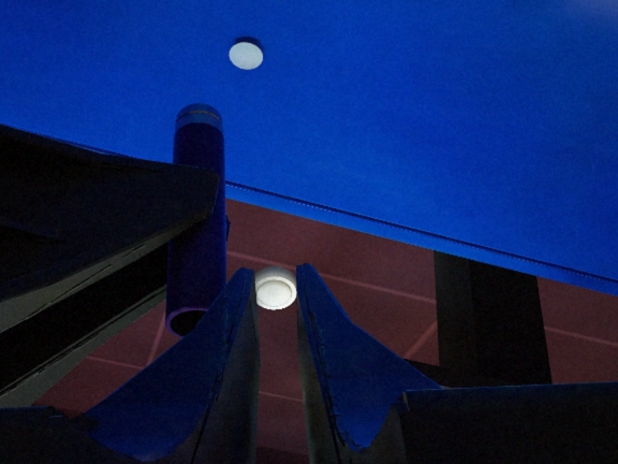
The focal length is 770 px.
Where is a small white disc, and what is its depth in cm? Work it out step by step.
Pixel: (239, 57)
Endpoints: (229, 55), (262, 55)
Apparent size = 262 - 229 = 33 px
Actual size ≈ 1.2 cm
Depth = focal length * actual size / apparent size = 770 * 1.2 / 33 = 28.0 cm
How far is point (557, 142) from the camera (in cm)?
29.8
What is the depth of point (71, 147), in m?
0.172
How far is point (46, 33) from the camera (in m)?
0.275
